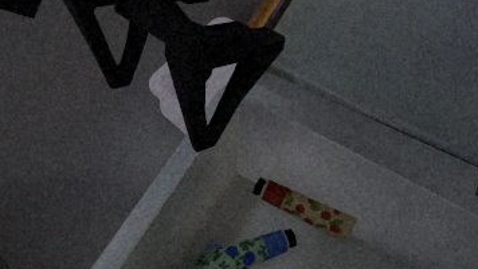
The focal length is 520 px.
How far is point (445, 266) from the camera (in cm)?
54.7
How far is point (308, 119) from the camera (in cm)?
52.4
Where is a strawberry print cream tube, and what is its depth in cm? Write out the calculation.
Location: (305, 207)
Opposite edges: (263, 187), (351, 231)
Span in the image = sqrt((351 - 263)**2 + (231 - 187)**2) = 98 px
True span ~ 10.9 cm
Depth = focal length * true span / span in the image = 520 * 10.9 / 98 = 57.8 cm
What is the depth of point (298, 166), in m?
0.553
